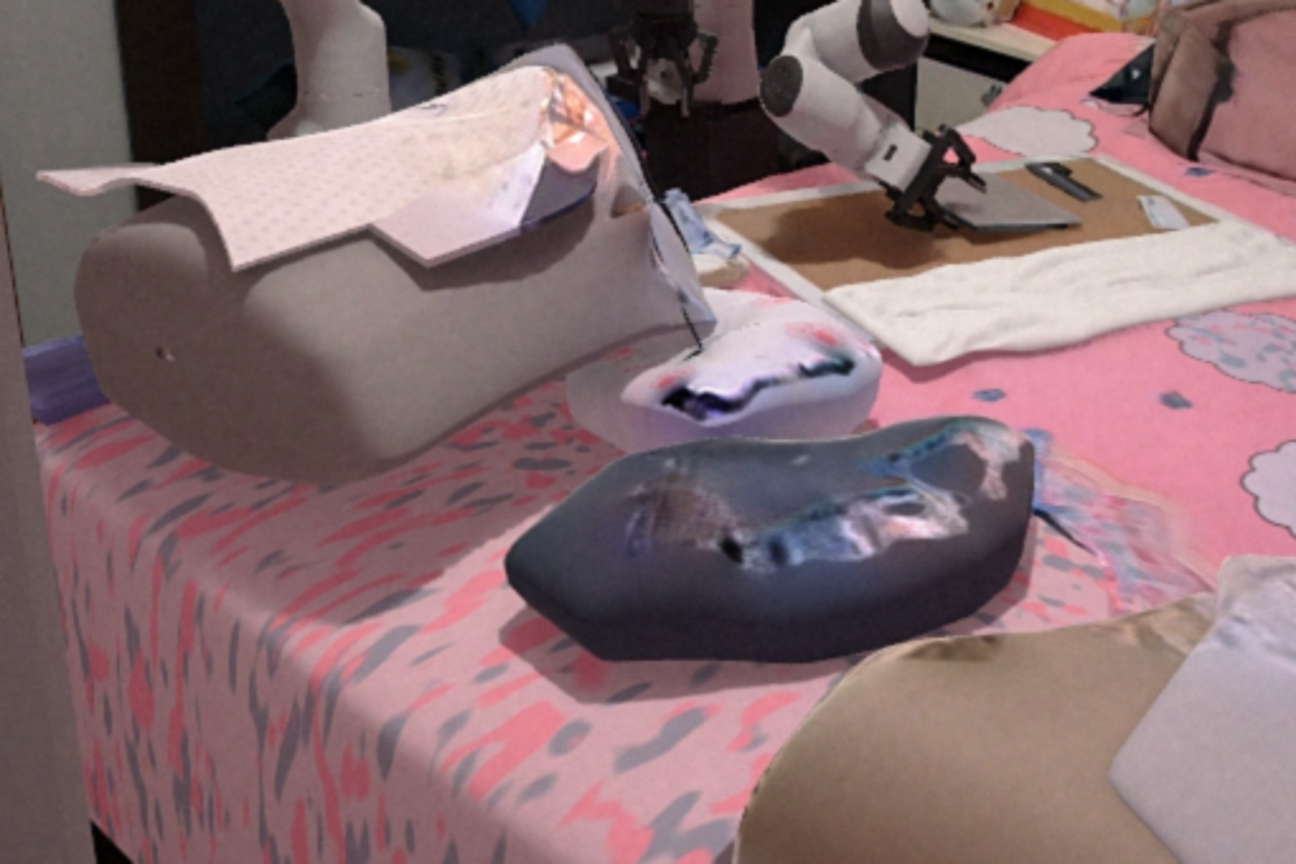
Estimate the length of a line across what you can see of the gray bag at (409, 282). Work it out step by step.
True span: about 55.2 cm
Edges: (112, 403), (655, 184)
Apparent span = sqrt((655 - 112)^2 + (403 - 184)^2) = 585 px
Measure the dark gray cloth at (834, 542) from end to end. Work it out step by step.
True span: about 42.6 cm
Edges: (506, 574), (1028, 524)
Apparent span = sqrt((1028 - 506)^2 + (574 - 524)^2) = 524 px
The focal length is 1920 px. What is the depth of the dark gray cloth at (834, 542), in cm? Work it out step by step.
Depth = focal length * true span / apparent span = 1920 * 42.6 / 524 = 156.1 cm
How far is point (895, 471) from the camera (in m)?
1.589
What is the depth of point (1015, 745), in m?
1.138
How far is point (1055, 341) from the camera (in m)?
2.058
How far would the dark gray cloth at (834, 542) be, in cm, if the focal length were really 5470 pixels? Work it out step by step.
Depth = focal length * true span / apparent span = 5470 * 42.6 / 524 = 444.7 cm
